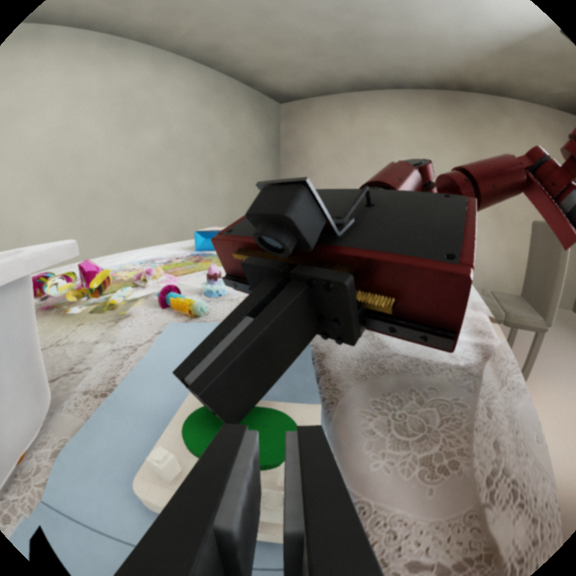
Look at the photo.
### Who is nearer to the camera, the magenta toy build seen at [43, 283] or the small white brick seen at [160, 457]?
the small white brick

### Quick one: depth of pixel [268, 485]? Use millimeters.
69 mm

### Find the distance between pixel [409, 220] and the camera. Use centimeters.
11.4 cm

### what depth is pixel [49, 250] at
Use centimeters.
8.6 cm

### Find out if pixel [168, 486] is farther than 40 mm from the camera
yep

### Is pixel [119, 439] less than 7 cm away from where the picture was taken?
nope

